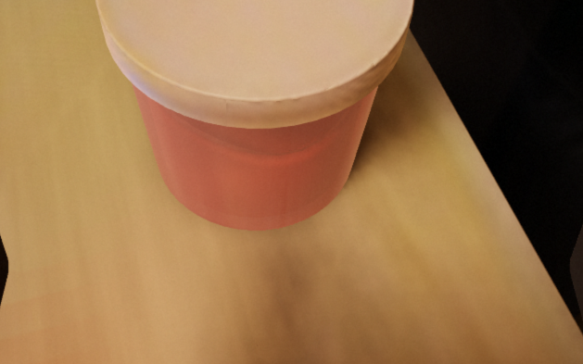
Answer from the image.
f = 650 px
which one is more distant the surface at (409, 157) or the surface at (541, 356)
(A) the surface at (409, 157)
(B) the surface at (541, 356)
(A) the surface at (409, 157)
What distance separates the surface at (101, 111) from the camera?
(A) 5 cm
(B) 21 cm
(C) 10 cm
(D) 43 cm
(B) 21 cm
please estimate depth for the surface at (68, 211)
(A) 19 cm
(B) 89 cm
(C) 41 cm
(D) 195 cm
(A) 19 cm
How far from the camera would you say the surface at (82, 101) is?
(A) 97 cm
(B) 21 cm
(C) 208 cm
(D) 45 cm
(B) 21 cm
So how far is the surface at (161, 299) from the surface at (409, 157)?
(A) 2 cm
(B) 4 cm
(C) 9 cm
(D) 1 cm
(C) 9 cm
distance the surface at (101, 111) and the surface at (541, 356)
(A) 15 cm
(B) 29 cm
(A) 15 cm
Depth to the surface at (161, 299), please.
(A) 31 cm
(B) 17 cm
(B) 17 cm
